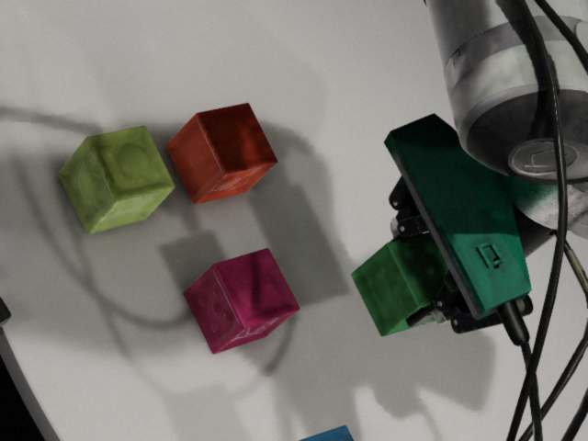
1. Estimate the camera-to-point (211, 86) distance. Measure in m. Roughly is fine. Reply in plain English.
1.5 m from the camera.
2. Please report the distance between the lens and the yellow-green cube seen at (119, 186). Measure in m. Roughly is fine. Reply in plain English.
The depth is 1.3 m.
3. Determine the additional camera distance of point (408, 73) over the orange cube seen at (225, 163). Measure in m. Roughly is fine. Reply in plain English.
By about 0.2 m.
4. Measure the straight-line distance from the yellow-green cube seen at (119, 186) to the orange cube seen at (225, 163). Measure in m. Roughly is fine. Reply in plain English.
It's about 0.1 m.
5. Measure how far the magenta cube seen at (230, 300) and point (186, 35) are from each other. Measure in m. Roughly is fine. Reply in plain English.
About 0.3 m apart.
